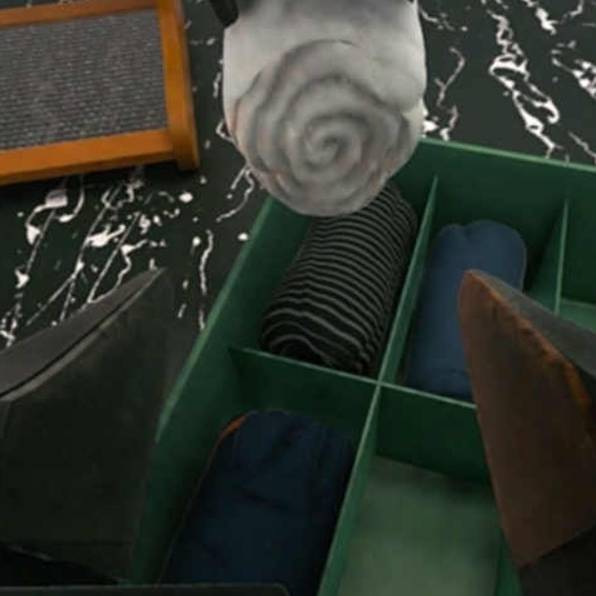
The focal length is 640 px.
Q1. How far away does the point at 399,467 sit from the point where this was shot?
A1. Approximately 0.283 m.

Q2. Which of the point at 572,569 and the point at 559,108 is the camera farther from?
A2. The point at 559,108.

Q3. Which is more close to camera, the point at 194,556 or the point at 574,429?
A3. The point at 574,429.

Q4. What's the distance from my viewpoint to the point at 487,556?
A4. Approximately 0.260 m.

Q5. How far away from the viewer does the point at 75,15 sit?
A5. Approximately 0.474 m.

